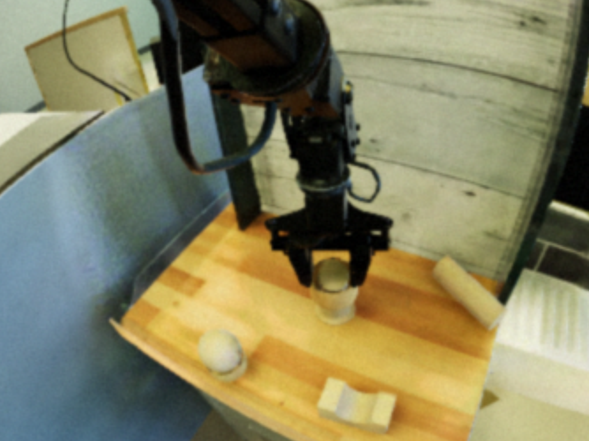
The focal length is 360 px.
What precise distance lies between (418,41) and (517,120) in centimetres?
10.6

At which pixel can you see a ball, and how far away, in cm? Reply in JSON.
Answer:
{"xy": [219, 353], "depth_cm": 29.5}

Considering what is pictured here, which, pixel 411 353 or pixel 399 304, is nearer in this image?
pixel 411 353

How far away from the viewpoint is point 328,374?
0.31 metres

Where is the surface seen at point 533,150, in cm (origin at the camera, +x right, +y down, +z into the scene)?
(20.6, -6.5, 26.1)

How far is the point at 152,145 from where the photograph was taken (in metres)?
0.47

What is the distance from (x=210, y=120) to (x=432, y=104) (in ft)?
1.24

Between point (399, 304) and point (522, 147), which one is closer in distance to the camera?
point (522, 147)

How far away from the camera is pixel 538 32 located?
20.2 centimetres

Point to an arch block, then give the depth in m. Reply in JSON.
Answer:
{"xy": [337, 397], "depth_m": 0.266}

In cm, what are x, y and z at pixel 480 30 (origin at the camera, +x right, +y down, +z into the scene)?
(14.2, -15.2, 22.8)

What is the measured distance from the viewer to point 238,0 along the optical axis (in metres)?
0.09

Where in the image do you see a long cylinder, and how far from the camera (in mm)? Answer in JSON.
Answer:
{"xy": [471, 300], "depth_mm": 327}

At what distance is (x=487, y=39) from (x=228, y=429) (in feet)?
2.94

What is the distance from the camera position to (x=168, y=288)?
16.51 inches

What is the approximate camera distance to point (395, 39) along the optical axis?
0.891 feet

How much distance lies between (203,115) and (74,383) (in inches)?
17.61

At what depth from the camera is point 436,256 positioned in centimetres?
39.7

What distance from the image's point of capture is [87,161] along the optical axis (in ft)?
1.28

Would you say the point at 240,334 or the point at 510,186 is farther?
the point at 240,334
